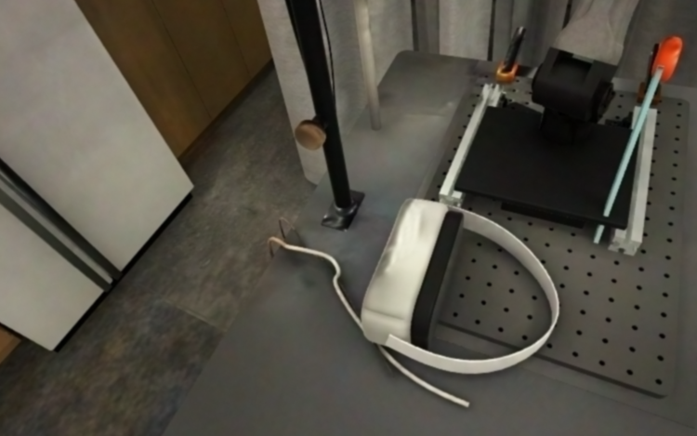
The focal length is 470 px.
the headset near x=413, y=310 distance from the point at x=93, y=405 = 157 centimetres
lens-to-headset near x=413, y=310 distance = 47 centimetres
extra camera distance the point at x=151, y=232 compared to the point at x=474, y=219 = 134 centimetres
